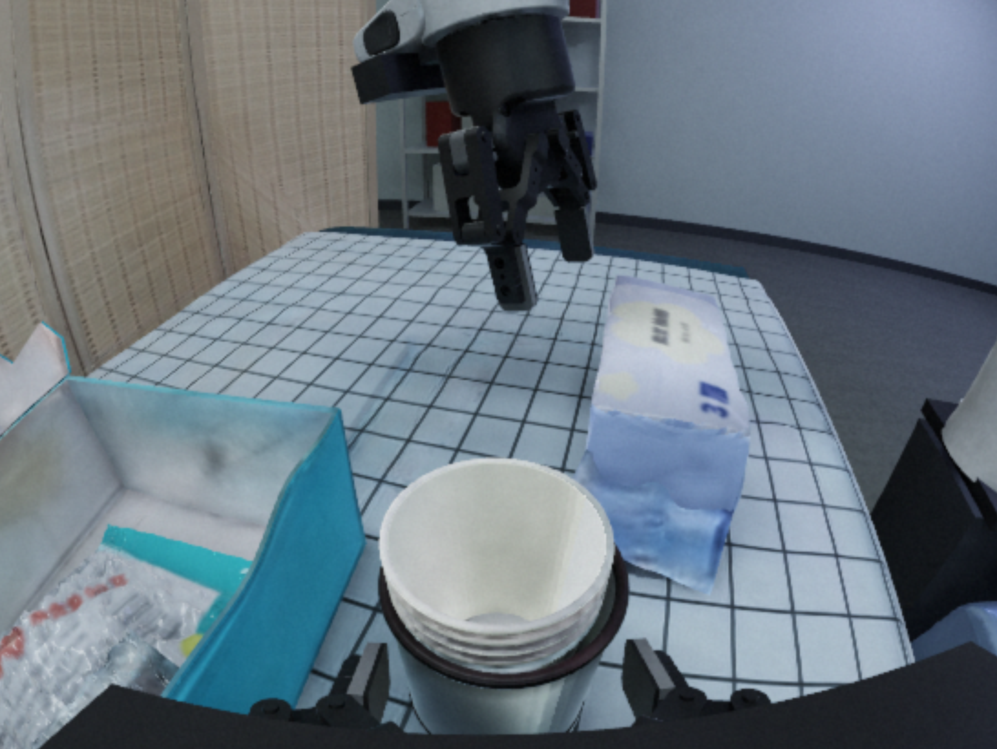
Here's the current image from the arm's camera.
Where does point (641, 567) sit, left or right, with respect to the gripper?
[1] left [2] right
2
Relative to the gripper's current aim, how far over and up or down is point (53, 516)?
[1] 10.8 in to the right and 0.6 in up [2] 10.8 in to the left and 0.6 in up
2
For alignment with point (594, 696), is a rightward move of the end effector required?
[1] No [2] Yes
2
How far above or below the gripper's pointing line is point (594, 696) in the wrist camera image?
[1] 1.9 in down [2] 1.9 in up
1
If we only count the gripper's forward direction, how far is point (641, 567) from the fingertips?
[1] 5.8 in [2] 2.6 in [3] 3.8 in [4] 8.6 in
3
